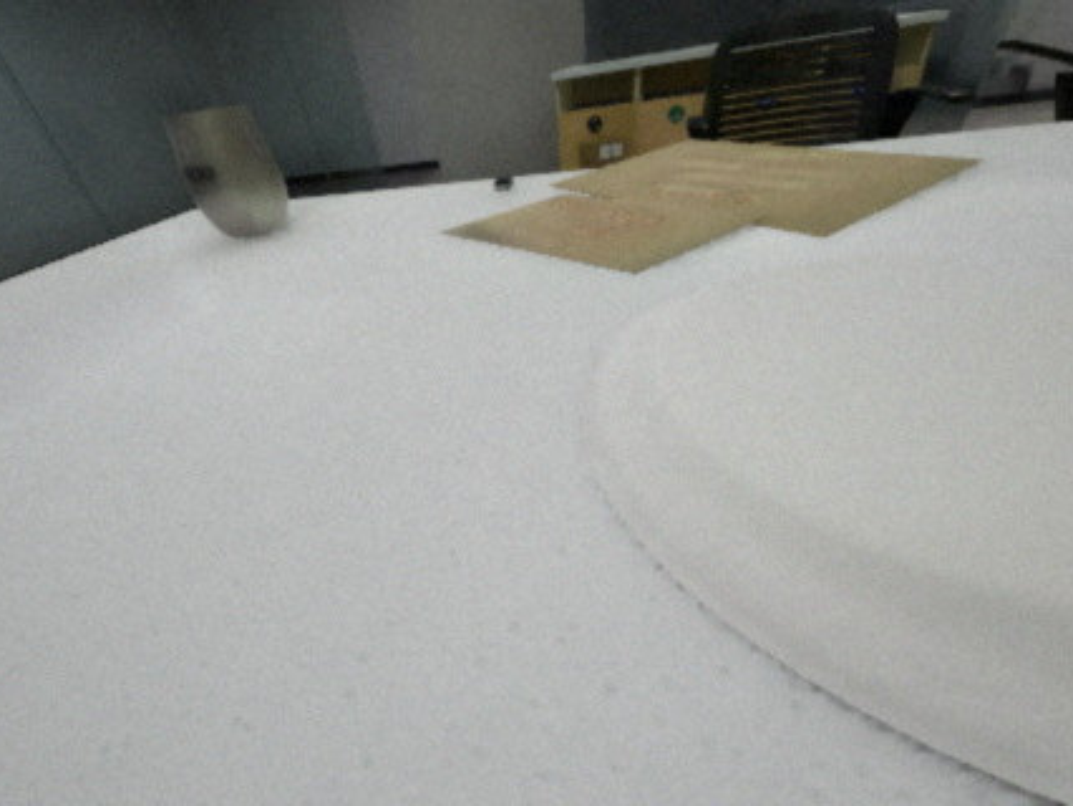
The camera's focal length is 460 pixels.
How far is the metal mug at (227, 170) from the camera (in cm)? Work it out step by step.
Actual size ≈ 8.4 cm
Edges: (186, 186), (271, 154)
Size in pixels = √((271 − 186)² + (186 − 154)²) = 91 px
Depth = focal length × actual size / size in pixels = 460 × 8.4 / 91 = 42.5 cm
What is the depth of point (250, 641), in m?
0.118
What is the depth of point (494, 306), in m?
0.261
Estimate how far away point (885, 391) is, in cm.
13.3
